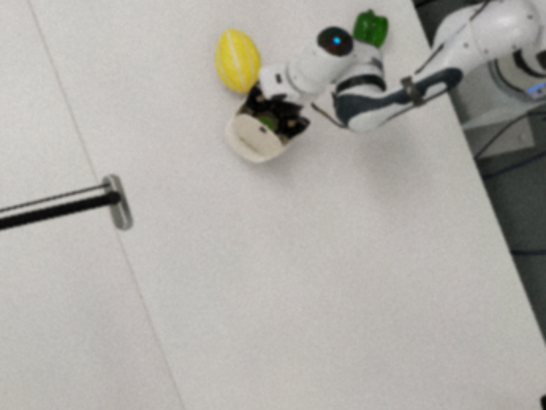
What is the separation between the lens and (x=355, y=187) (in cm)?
324.7

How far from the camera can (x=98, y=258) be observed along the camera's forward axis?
123.47 inches

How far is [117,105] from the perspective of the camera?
317.4 cm

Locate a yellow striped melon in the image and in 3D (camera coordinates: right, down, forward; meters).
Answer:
(246,62), at (-0.057, -0.302, 3.139)

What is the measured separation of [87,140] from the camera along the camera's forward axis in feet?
10.354

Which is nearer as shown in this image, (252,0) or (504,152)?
(252,0)

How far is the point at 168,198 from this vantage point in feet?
10.410

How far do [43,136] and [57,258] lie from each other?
259mm

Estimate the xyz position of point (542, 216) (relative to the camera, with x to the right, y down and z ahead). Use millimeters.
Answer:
(753, 31, 4117)

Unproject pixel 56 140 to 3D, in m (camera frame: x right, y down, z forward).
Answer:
(-0.457, -0.137, 3.146)

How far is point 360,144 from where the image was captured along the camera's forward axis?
3.259 metres

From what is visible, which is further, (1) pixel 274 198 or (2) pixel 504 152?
(2) pixel 504 152

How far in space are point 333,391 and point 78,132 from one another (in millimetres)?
778

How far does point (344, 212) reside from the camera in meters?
3.237

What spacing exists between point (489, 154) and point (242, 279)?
3.819ft

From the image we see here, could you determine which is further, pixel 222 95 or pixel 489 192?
pixel 489 192

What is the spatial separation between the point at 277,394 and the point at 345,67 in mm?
747

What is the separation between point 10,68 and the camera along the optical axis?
10.317ft
